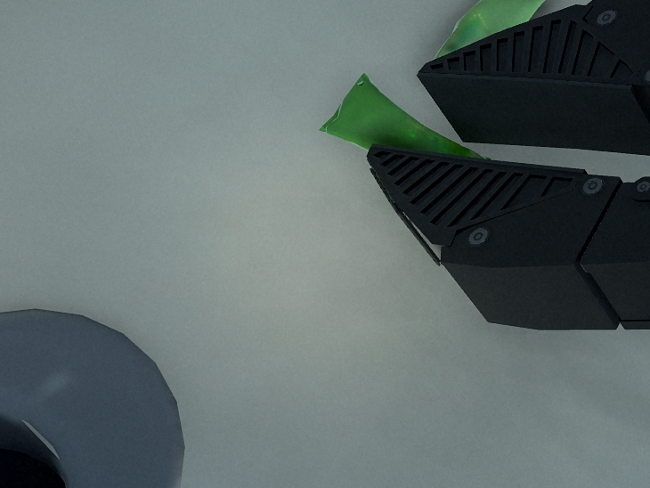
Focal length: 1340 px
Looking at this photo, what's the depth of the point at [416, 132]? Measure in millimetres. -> about 351 mm
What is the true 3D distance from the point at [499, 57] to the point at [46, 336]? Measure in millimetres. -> about 146 mm
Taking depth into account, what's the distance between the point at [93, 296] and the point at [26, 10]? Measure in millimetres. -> about 106 mm
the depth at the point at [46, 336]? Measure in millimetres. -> about 375 mm
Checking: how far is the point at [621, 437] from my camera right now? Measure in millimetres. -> about 354 mm
